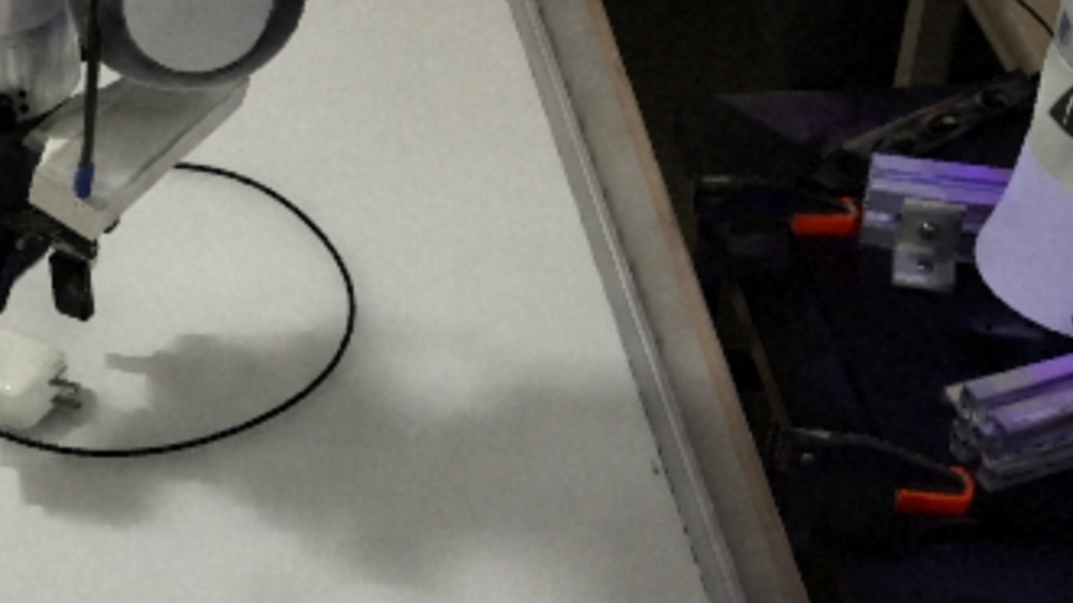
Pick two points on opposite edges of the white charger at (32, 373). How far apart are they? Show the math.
True size ≈ 4.6 cm
Edges: (32, 340), (32, 423)
Apparent size = 423 − 340 = 83 px
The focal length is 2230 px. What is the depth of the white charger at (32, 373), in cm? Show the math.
Distance = focal length × true size / apparent size = 2230 × 4.6 / 83 = 123.6 cm
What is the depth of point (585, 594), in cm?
109.7
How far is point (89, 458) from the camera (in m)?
1.163
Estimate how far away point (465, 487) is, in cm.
115.3
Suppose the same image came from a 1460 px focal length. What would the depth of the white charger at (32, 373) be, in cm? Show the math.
Distance = focal length × true size / apparent size = 1460 × 4.6 / 83 = 80.9 cm
